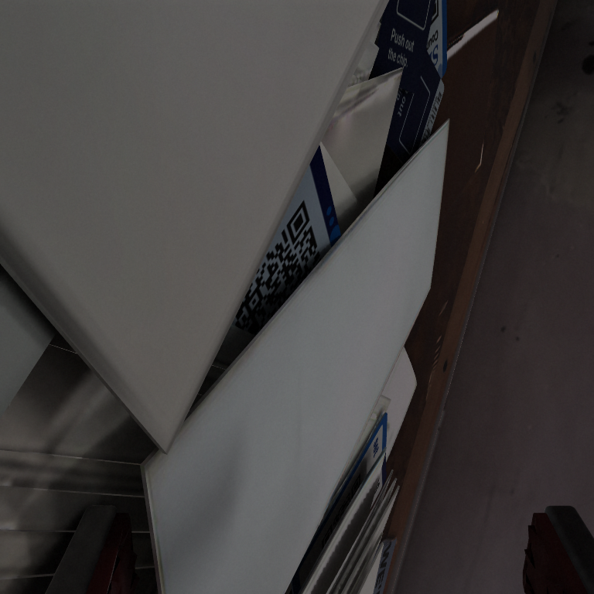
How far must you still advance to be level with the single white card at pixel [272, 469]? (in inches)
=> Something like 1.4 in.
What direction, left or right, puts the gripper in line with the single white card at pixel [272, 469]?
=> From what I can see, left.
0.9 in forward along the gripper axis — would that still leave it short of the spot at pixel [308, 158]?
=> yep
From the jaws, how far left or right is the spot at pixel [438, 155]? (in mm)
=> From here, 59 mm to the right.
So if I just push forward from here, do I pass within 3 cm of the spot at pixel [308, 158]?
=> nope
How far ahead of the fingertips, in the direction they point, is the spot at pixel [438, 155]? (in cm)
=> About 21.3 cm, forward only.
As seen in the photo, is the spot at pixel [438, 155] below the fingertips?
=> Nope.
